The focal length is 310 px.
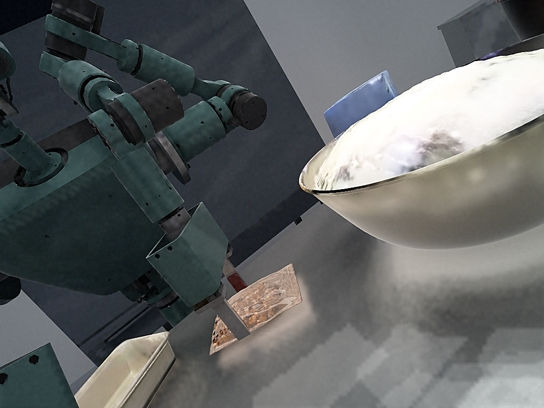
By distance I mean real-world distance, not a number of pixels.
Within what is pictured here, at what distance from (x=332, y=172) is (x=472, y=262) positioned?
6.35 inches

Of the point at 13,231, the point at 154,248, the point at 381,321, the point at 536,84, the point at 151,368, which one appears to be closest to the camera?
the point at 536,84

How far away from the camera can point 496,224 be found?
24.5cm

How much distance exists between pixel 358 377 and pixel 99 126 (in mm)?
355

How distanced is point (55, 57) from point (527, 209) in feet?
2.146

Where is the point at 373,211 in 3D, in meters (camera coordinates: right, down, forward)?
(0.091, 0.007, 0.275)

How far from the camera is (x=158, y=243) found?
1.187 feet

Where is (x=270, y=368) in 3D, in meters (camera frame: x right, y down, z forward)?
(-0.001, 0.174, 0.325)

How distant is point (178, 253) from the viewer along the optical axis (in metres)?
0.321

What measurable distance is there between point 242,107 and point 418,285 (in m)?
0.486

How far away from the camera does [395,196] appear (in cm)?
24.6

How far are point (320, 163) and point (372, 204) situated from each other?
19.5 cm

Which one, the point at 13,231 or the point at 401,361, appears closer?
the point at 401,361

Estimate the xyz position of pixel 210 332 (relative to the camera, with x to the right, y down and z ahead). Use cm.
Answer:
(-9.2, 19.1, 45.7)

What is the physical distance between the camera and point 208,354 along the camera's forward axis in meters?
0.412

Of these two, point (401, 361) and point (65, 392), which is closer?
point (65, 392)

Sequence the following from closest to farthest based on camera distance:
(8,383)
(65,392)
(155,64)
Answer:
(8,383) → (65,392) → (155,64)

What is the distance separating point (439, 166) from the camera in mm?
212

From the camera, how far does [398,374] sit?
243mm

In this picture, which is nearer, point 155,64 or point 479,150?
point 479,150

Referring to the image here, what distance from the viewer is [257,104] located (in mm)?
664

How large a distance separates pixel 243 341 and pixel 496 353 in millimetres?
272

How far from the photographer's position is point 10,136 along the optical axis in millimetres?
455
